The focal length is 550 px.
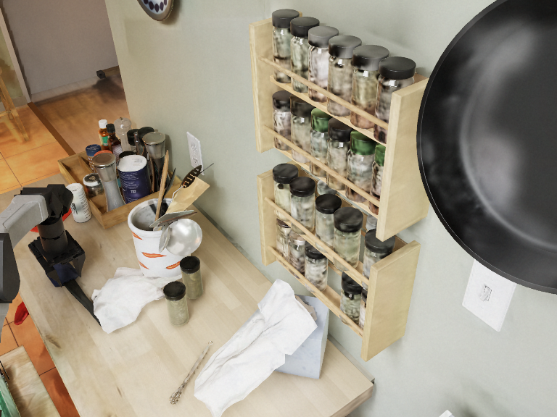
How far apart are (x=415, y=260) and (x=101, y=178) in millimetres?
962

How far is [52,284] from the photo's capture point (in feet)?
4.587

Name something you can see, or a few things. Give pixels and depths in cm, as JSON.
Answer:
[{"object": "large white cloth", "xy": [278, 312], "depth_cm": 111.3}, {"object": "ladle", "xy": [186, 237], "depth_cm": 122.1}, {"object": "small white cloth", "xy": [131, 289], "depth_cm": 130.7}, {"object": "wooden spice shelf", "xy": [389, 276], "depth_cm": 86.1}]

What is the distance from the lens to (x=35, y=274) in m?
1.428

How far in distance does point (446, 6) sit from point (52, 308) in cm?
112.6

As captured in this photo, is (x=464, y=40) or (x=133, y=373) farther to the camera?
(x=133, y=373)

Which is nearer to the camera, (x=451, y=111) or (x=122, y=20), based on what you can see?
(x=451, y=111)

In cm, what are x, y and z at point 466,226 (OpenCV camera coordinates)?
(19.6, 1.9, 56.8)

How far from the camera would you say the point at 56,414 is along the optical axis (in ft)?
3.840

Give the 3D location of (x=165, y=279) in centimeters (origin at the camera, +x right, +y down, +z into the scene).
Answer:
(-27.9, 17.7, 134.9)

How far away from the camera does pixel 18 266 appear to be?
1452mm

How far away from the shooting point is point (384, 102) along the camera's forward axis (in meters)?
0.696

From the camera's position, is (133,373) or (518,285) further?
(133,373)

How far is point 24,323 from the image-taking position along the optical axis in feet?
8.125

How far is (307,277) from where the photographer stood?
1.071 m

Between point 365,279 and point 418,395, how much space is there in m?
0.332

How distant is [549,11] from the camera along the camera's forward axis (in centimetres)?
49.1

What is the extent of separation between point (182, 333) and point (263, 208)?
1.323 ft
